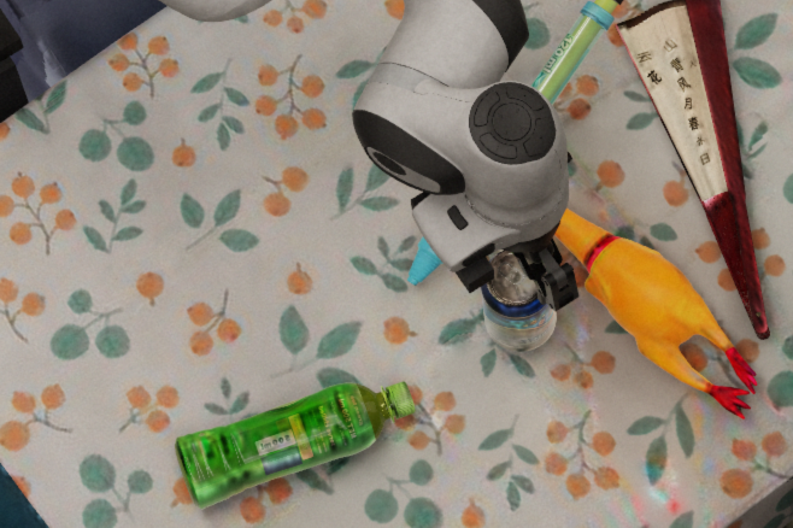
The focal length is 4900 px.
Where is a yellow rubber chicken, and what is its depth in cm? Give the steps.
Location: (659, 333)
Opposite edges: (631, 334), (690, 283)
Apparent span = √((690 - 631)² + (334 - 283)²) = 78 px
Actual span ≈ 7.0 cm
Depth = focal length · actual span / apparent span = 4900 · 7.0 / 78 = 439.7 cm
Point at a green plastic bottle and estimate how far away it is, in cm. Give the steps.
Location: (233, 450)
Opposite edges: (183, 475), (392, 405)
Apparent span = √((392 - 183)² + (475 - 405)²) = 220 px
Actual span ≈ 19.7 cm
Depth = focal length · actual span / apparent span = 4900 · 19.7 / 220 = 438.8 cm
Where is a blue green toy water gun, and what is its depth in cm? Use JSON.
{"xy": [593, 23], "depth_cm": 442.5}
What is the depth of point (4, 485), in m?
4.387
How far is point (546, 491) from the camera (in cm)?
437.8
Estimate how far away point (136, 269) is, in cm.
445.3
